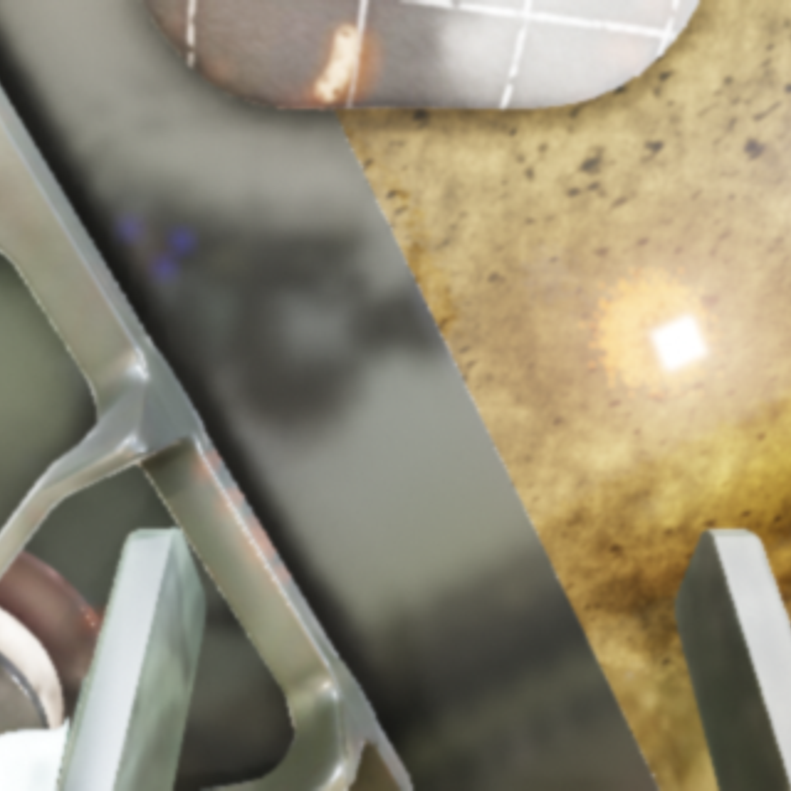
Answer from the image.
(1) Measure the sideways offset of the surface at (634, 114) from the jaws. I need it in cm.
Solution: 5.6 centimeters right
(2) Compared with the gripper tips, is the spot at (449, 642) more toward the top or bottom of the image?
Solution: Bottom
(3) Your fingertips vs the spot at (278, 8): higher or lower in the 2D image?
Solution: Lower
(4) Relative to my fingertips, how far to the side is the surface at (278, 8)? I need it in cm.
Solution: 3.4 centimeters left
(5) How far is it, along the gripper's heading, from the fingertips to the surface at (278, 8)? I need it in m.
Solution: About 0.124 meters
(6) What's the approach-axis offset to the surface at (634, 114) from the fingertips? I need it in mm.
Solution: About 143 millimeters
